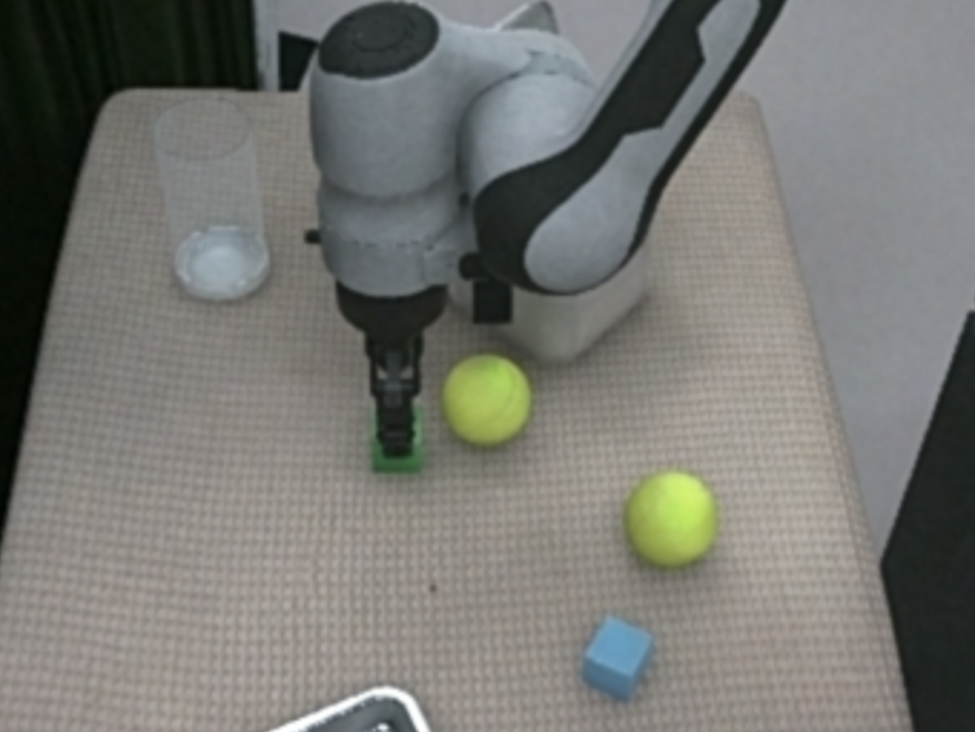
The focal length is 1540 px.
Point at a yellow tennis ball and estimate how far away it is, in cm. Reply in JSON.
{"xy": [477, 409], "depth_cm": 113.6}
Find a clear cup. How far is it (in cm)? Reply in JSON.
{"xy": [210, 127], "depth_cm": 122.3}
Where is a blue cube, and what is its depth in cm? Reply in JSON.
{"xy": [626, 667], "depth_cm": 102.2}
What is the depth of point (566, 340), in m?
1.226
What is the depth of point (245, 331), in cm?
123.6
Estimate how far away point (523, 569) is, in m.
1.108
